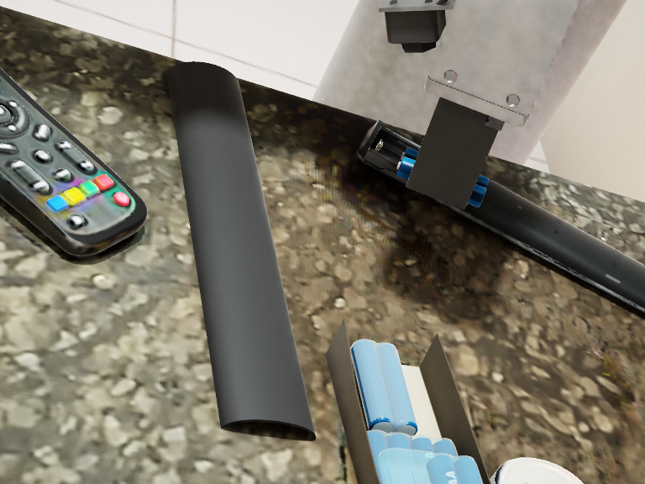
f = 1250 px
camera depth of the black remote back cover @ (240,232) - 0.54 meters.
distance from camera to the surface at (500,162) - 0.70 meters.
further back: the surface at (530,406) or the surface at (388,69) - The surface at (388,69).
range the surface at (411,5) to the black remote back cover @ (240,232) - 0.13 meters.
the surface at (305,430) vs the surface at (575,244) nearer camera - The surface at (305,430).
